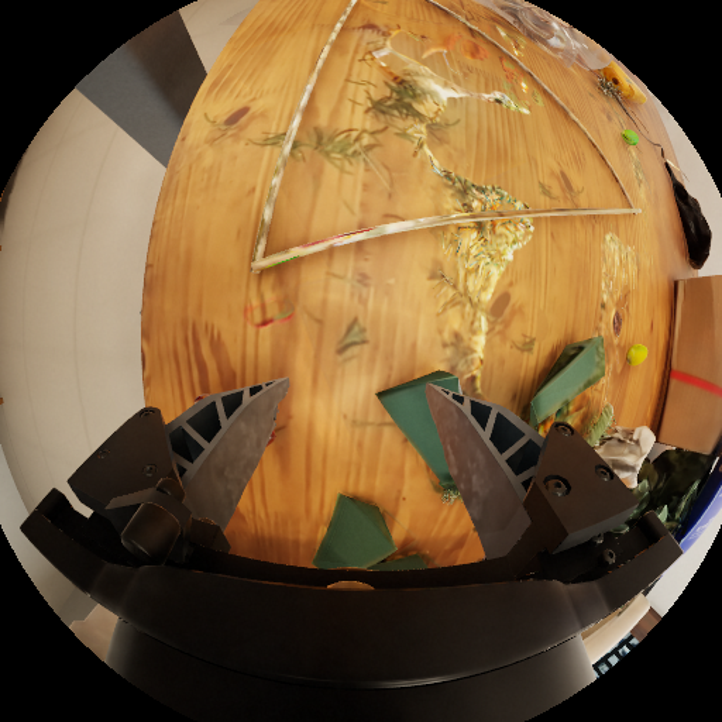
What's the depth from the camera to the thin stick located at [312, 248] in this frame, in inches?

5.3

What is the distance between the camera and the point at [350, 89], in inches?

5.0

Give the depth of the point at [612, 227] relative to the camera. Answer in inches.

6.8

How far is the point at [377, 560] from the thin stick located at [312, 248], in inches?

7.7

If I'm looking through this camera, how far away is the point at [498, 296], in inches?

6.6

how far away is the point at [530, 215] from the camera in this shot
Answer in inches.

5.7

